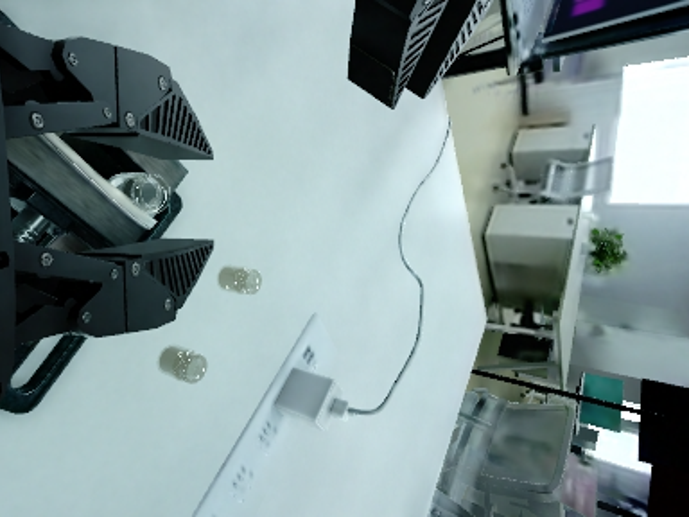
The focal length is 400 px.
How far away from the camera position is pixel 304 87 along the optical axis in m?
0.372

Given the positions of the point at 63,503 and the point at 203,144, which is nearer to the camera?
the point at 203,144

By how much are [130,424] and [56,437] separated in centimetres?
4.4

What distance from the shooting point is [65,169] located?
0.171m

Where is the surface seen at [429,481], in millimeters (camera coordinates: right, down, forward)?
(163, 432, 794)

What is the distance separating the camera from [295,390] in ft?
1.217

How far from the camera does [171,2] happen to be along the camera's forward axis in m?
0.253

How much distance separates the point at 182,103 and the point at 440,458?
0.867 m

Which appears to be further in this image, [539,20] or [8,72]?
[539,20]

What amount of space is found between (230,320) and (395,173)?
322 millimetres

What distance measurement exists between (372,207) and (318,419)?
0.855ft

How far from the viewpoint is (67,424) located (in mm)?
222

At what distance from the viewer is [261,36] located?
32.2 centimetres

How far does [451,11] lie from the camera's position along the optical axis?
197 mm

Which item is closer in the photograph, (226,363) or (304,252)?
(226,363)

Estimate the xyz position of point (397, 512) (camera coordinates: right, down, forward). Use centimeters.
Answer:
(8.5, 41.5, 66.7)

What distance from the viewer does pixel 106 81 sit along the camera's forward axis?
0.369 feet
